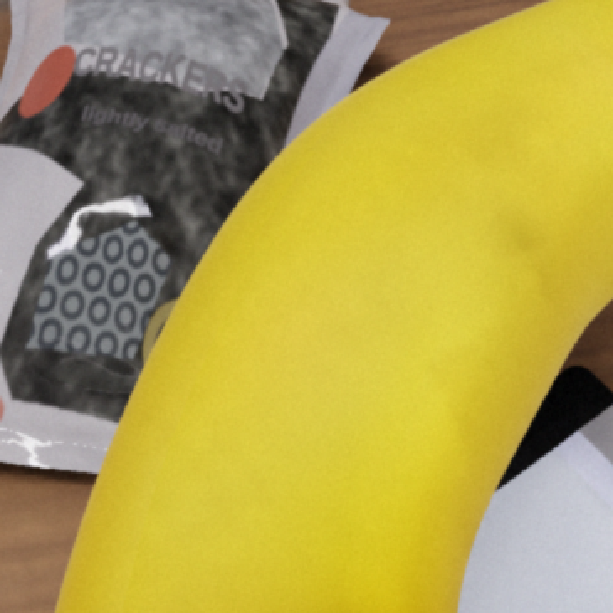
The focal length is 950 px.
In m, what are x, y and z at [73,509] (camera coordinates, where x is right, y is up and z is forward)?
(-0.052, -0.045, 0.213)

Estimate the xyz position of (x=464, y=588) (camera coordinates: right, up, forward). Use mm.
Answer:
(31, -56, 195)

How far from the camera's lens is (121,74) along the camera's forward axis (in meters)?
0.217

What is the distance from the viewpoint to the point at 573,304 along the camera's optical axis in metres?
0.098

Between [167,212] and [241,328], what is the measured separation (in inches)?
5.09

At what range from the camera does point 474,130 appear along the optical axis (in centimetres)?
9.3

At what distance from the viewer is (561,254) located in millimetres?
93

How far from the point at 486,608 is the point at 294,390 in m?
0.131

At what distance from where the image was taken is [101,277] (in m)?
0.202

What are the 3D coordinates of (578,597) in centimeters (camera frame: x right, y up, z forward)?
(5.3, -5.7, 19.5)

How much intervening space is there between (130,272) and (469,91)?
0.120 meters

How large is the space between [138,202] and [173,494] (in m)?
0.138

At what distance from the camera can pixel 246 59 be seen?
23.0cm

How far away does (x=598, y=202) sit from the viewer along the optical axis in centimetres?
9.8

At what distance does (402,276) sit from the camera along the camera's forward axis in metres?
0.084

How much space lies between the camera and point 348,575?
73mm

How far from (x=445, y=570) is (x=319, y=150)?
0.130 ft

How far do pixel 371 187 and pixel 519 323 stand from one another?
1.8 cm
